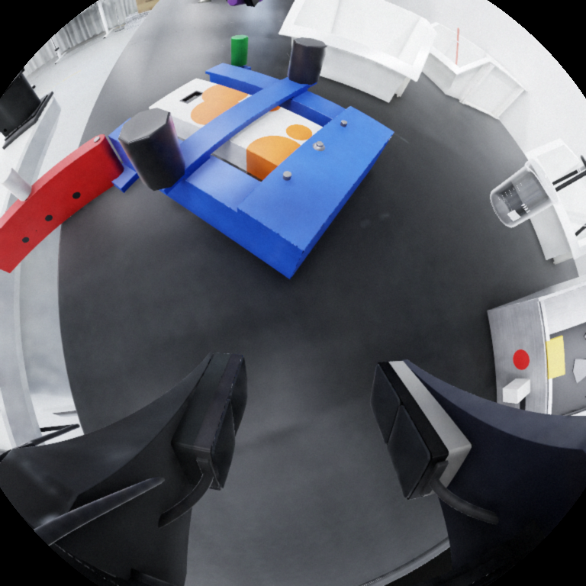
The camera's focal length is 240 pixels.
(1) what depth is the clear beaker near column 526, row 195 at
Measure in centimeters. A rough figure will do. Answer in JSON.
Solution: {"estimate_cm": 15}
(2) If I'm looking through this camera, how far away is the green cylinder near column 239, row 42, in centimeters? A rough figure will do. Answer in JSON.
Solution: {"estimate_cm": 12}
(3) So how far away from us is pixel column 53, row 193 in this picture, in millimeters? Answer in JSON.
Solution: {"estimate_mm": 100}
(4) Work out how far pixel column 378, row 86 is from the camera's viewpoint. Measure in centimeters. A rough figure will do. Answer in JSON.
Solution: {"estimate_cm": 19}
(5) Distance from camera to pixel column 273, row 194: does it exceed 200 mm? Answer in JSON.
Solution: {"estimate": false}
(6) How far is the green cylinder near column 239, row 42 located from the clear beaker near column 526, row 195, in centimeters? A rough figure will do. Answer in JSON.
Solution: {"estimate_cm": 30}
